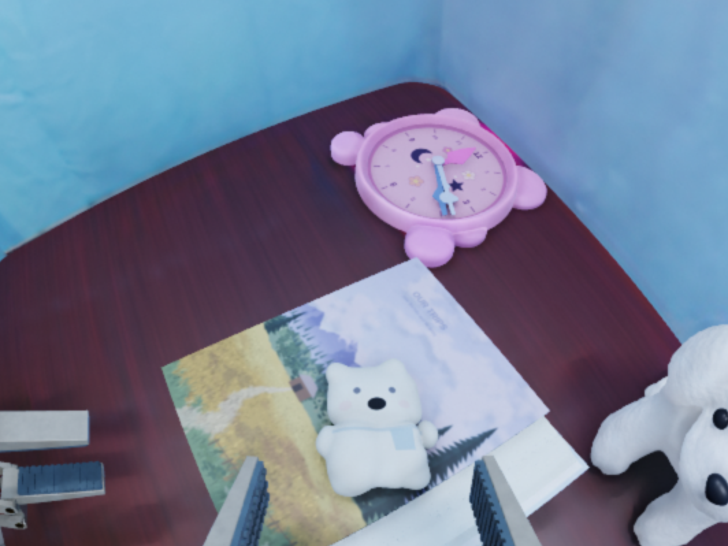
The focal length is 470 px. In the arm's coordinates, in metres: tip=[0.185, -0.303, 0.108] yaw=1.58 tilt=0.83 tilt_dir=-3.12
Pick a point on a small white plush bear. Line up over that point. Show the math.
Small white plush bear: pixel (374, 416)
Where the gripper would land: (370, 478)
Offset right in the image ≈ 0.001 m
Offset up in the image ≈ 0.032 m
Image right, in the arm's axes = (cos(yaw), sin(yaw)) = (cos(1.58), sin(1.58)) = (-0.009, 1.000)
Image up, in the arm's axes = (-sin(yaw), cos(yaw)) = (-1.000, -0.009)
Move = offset right × image right + offset up × image up = 0.001 × (-0.009, 1.000) + 0.032 × (-1.000, -0.009) = (-0.032, 0.001) m
New position = tip + move = (0.185, -0.303) + (-0.032, 0.001) = (0.153, -0.302) m
Length of the move = √((-0.032)² + 0.001²) = 0.032 m
Lined up before the move (within 0.02 m)? 0.032 ≥ 0.02, so no
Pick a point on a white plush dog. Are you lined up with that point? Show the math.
White plush dog: pixel (709, 409)
Where the gripper would land: (370, 478)
Offset right in the image ≈ 0.183 m
Offset up in the image ≈ 0.017 m
Image right, in the arm's axes = (cos(yaw), sin(yaw)) = (cos(1.58), sin(1.58)) = (-0.009, 1.000)
Image up, in the arm's axes = (-sin(yaw), cos(yaw)) = (-1.000, -0.009)
Move = offset right × image right + offset up × image up = 0.183 × (-0.009, 1.000) + 0.017 × (-1.000, -0.009) = (-0.019, 0.183) m
New position = tip + move = (0.185, -0.303) + (-0.019, 0.183) = (0.166, -0.120) m
Length of the move = √((-0.019)² + 0.183²) = 0.184 m
Lined up (within 0.02 m)? 0.184 ≥ 0.02, so no
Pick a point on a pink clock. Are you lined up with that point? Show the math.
Pink clock: pixel (424, 184)
Where the gripper would land: (370, 478)
Offset right in the image ≈ 0.056 m
Offset up in the image ≈ 0.296 m
Image right, in the arm's axes = (cos(yaw), sin(yaw)) = (cos(1.58), sin(1.58)) = (-0.009, 1.000)
Image up, in the arm's axes = (-sin(yaw), cos(yaw)) = (-1.000, -0.009)
Move = offset right × image right + offset up × image up = 0.056 × (-0.009, 1.000) + 0.296 × (-1.000, -0.009) = (-0.297, 0.053) m
New position = tip + move = (0.185, -0.303) + (-0.297, 0.053) = (-0.112, -0.250) m
Length of the move = √((-0.297)² + 0.053²) = 0.302 m
Lined up (within 0.02 m)? 0.302 ≥ 0.02, so no
